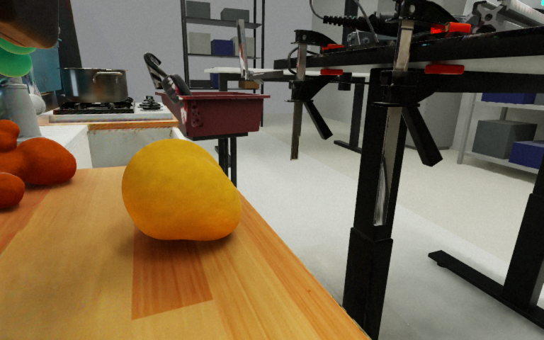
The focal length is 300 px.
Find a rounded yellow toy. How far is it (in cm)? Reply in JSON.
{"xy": [156, 180], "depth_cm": 13.5}
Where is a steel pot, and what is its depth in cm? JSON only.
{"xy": [80, 86], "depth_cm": 57.6}
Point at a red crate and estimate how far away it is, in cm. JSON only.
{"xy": [235, 113], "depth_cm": 127.3}
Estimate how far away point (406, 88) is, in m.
0.360
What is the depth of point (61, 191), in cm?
23.3
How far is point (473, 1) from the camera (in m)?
0.559
